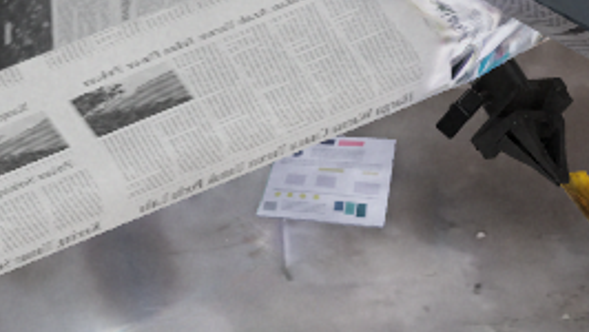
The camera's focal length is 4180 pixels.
Guess how far the thin rectangular panel located at <585, 187> is from the lens.
Answer: approx. 4.37 m
How far would I have to move to get from the crumpled newspaper located at <499, 49> to the printed card located at <359, 189> in a straight line?
Answer: approx. 0.58 m
Find the depth of the spot at <189, 266>.
Answer: approx. 4.56 m
I'm wondering how far the spot at <9, 330> is from the thin rectangular panel located at <585, 187>.
Answer: approx. 0.64 m
The crumpled newspaper located at <499, 49>: more than 8 m from the lens or not?
Answer: no
